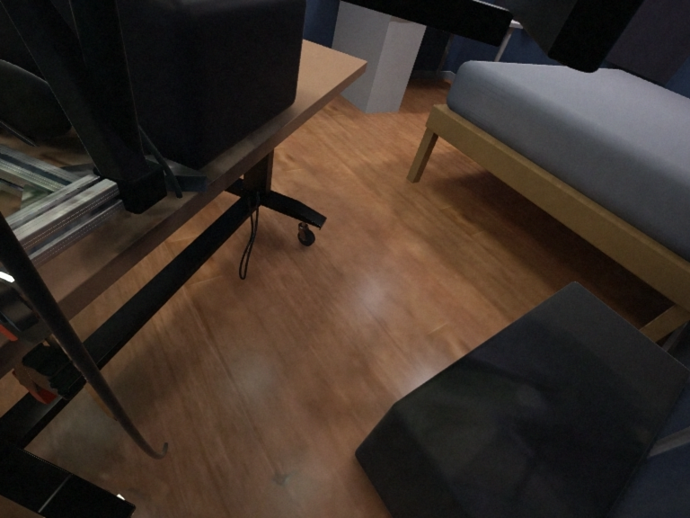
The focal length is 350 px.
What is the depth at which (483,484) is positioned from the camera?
0.668 meters

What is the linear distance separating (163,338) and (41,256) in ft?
2.694

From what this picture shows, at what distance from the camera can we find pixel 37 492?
2.150 ft

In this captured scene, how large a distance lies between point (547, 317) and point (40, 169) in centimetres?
117.5

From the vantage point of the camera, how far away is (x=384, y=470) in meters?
0.846

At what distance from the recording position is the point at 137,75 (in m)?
0.425

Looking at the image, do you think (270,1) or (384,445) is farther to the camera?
(384,445)

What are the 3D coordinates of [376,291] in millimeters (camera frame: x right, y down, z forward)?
(130, 133, 1431)

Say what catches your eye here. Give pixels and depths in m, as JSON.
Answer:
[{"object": "black box", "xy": [444, 443], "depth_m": 0.705}]

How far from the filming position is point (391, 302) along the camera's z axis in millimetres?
1407

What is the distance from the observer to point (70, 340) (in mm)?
97

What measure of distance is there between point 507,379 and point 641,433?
0.328m

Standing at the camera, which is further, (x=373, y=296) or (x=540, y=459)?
(x=373, y=296)

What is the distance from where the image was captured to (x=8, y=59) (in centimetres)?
47.4

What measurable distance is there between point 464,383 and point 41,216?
811mm

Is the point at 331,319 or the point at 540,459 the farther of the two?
the point at 331,319

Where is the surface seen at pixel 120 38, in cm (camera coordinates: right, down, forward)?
(-20.9, -20.6, 32.9)

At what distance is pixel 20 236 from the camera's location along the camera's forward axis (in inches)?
12.78
